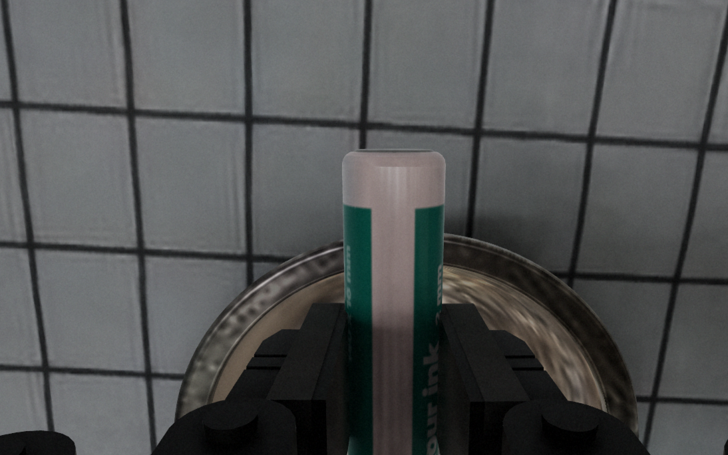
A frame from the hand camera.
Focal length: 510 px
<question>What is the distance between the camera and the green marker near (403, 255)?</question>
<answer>The green marker near (403, 255) appears at a camera distance of 7.5cm.</answer>
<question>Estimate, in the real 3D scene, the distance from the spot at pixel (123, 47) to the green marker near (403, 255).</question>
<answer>The distance of the spot at pixel (123, 47) from the green marker near (403, 255) is about 13.8cm.</answer>
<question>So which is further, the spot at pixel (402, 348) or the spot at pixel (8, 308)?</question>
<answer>Comparing the spot at pixel (8, 308) and the spot at pixel (402, 348), the more distant object is the spot at pixel (8, 308).</answer>
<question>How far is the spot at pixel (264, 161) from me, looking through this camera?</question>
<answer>The spot at pixel (264, 161) lies at roughly 17.3cm from the camera.</answer>
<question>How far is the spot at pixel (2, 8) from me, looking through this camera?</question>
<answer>The spot at pixel (2, 8) has a depth from the camera of 16.7cm.</answer>
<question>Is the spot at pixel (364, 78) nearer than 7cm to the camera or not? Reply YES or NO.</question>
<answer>NO</answer>
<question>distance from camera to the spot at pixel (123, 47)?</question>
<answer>The spot at pixel (123, 47) lies at roughly 16.7cm from the camera.</answer>
